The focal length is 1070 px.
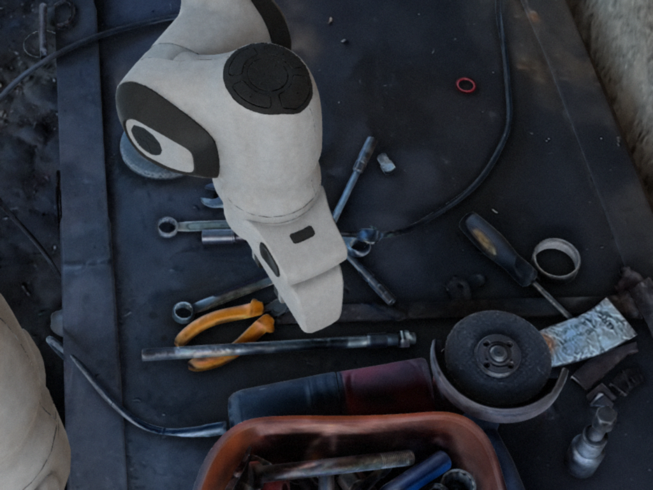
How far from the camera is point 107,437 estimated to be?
1045mm

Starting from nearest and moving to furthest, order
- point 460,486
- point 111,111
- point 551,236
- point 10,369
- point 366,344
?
point 10,369 < point 460,486 < point 366,344 < point 551,236 < point 111,111

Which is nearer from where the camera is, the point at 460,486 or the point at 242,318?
the point at 460,486

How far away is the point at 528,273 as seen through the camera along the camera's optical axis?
114.2 centimetres

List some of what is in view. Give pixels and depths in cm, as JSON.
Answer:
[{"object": "silver squeezed tube", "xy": [572, 347], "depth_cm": 110.1}, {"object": "dark ridged scrap", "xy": [627, 377], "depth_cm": 109.3}, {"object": "pliers", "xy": [231, 313], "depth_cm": 111.6}, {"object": "screwdriver", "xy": [469, 222], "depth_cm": 117.4}, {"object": "long steel rod", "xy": [194, 352], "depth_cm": 107.5}]

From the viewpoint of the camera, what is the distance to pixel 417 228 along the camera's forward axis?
3.861ft

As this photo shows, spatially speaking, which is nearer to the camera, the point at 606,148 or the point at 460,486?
the point at 460,486

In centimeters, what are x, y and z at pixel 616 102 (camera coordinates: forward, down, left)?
(140.5, -18.7, -38.1)

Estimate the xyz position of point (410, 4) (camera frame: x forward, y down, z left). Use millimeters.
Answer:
(1400, -315, -110)

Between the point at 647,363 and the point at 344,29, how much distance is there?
57.0 cm

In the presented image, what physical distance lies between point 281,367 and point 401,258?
0.187m

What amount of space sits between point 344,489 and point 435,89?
21.08 inches

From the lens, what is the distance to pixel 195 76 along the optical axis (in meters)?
0.850

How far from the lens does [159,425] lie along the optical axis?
1.061 m

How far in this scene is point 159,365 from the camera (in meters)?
1.099

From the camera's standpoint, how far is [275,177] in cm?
86.8

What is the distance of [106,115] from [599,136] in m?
0.592

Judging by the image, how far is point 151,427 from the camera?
1.045 meters
